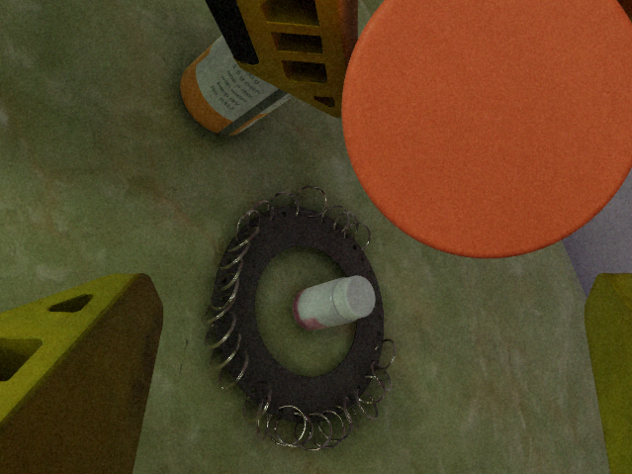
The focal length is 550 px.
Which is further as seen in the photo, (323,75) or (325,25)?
(323,75)

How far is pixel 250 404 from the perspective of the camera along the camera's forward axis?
1.087 ft

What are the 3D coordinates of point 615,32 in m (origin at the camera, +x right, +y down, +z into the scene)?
(0.044, -0.030, 0.075)

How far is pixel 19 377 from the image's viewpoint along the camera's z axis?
78 millimetres

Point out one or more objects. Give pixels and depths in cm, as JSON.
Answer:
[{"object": "grey ring", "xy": [271, 243], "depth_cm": 36.1}, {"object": "small white capped bottle", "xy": [319, 298], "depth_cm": 34.3}]

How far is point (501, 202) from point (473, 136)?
0.012m

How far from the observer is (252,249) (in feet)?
1.150

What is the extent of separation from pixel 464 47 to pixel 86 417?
7.8 centimetres

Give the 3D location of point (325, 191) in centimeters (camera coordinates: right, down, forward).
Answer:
(0.8, -3.4, 41.2)

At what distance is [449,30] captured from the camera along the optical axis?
0.078m

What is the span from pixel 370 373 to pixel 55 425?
32.5 centimetres

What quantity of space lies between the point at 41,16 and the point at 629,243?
1.982 ft

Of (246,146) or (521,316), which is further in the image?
(521,316)

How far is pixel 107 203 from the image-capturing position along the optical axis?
0.310 meters

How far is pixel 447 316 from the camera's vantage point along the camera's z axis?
1.528 feet

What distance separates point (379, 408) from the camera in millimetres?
392

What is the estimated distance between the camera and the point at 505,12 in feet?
0.250

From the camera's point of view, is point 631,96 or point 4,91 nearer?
point 631,96
